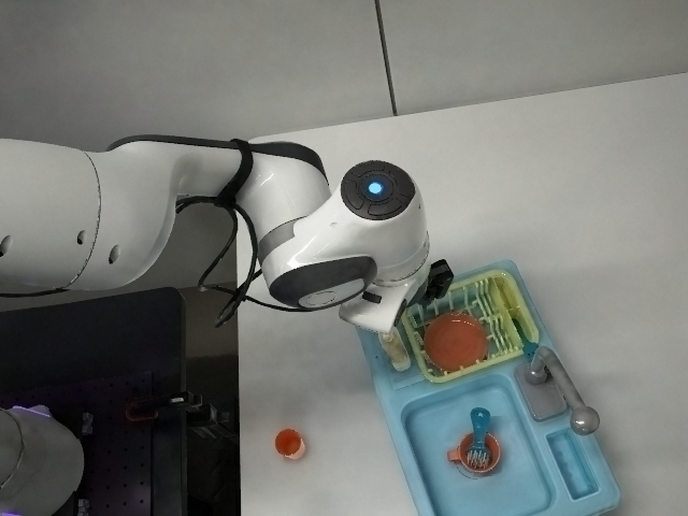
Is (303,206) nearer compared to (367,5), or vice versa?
(303,206)

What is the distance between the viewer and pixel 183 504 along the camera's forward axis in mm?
1088

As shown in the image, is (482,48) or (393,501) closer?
(393,501)

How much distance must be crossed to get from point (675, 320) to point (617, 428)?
0.201 meters

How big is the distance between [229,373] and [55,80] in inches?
36.84

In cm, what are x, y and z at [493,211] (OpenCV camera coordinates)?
(26.2, -8.2, 132.9)

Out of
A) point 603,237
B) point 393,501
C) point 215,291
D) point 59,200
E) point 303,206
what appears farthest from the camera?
point 215,291

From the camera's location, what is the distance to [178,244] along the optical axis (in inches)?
73.41

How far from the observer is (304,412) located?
1228 mm

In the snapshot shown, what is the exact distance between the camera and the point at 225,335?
6.634 feet

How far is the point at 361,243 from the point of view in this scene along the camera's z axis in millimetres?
724

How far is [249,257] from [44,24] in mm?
502

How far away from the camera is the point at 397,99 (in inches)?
55.23

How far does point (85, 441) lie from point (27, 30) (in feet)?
2.084

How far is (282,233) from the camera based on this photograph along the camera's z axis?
0.743 metres

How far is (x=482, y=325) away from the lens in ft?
3.943

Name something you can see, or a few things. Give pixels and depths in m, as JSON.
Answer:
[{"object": "grey toy faucet", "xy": [538, 374], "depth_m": 1.044}, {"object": "yellow green basket", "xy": [502, 297], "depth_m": 1.196}, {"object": "blue toy utensil", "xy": [473, 454], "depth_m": 1.098}, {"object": "cream toy", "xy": [400, 364], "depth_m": 1.086}, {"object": "orange cup", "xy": [295, 445], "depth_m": 1.204}]

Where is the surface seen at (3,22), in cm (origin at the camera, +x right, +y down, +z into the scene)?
(-51.8, -35.9, 115.6)
